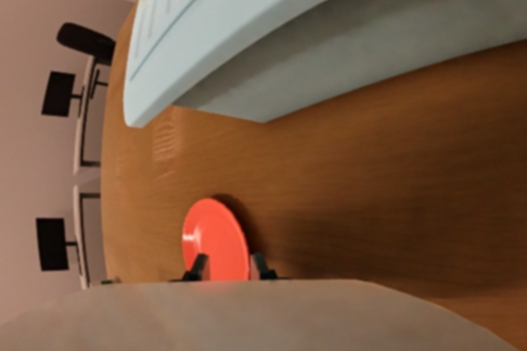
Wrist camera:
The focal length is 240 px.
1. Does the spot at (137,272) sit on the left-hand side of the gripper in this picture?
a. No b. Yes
b
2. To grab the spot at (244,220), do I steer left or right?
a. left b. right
b
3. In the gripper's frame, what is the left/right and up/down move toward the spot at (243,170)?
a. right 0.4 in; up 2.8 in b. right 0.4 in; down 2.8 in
a
